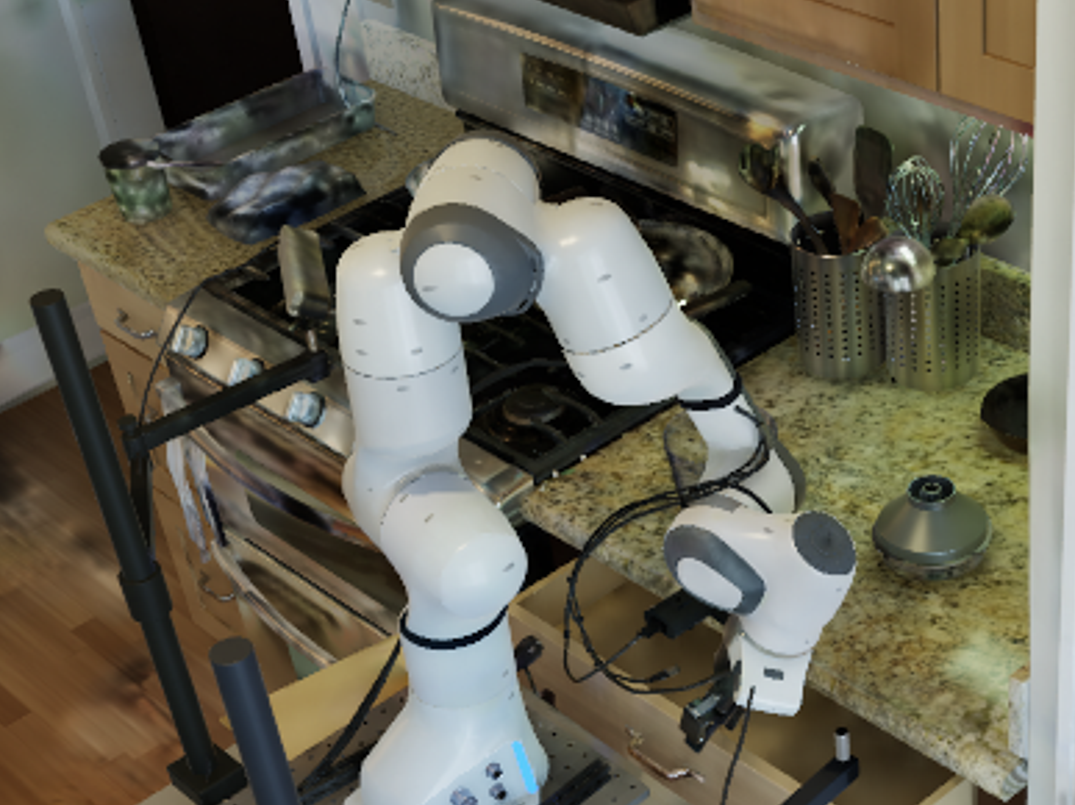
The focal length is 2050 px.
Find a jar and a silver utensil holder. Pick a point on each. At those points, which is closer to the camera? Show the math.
Jar: at (126, 170), depth ≈ 310.7 cm
Silver utensil holder: at (962, 298), depth ≈ 252.8 cm
Comparison: 252.8 < 310.7
Closer: silver utensil holder
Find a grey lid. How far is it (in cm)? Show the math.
Pixel: (912, 545)
Opposite edges: (894, 571), (969, 497)
Size in pixels = √((969 - 894)² + (571 - 497)²) = 105 px
True size ≈ 11.9 cm
Depth = focal length × true size / size in pixels = 2050 × 11.9 / 105 = 232.3 cm
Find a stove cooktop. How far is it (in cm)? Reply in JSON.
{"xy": [609, 431], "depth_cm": 258.6}
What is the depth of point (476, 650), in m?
2.034
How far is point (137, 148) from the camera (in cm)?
312.8
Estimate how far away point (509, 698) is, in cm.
210.7
